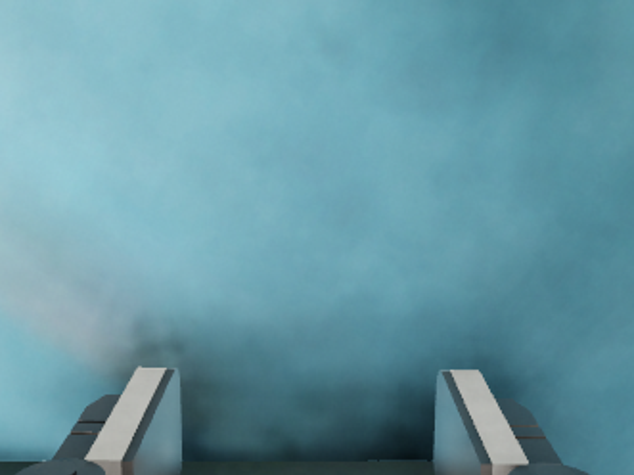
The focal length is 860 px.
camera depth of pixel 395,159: 6 inches
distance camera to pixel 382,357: 6 inches
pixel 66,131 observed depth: 6 inches
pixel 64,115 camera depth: 6 inches
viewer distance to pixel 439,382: 6 inches
